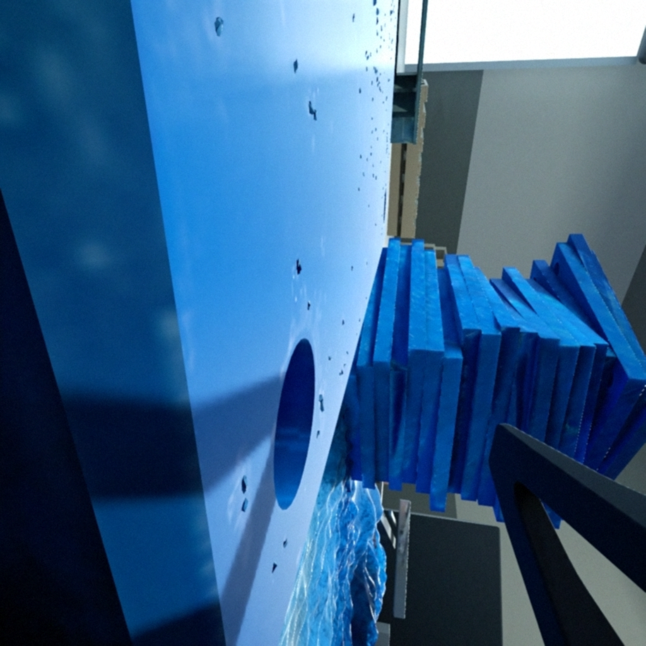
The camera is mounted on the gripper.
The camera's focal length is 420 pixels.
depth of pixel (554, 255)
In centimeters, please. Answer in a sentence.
The camera sees pixel (554, 255) at a depth of 110.7 centimeters.
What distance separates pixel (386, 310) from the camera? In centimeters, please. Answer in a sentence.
Pixel (386, 310) lies at roughly 87.6 centimeters from the camera.
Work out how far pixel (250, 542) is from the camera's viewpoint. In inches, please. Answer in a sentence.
From where the picture was taken, pixel (250, 542) is about 2.7 inches away.
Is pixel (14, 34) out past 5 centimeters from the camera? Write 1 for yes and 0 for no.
0
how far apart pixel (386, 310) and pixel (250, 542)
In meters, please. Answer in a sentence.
The segment joining pixel (386, 310) and pixel (250, 542) has a length of 0.822 meters.
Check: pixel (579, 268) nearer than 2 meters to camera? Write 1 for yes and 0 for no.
1
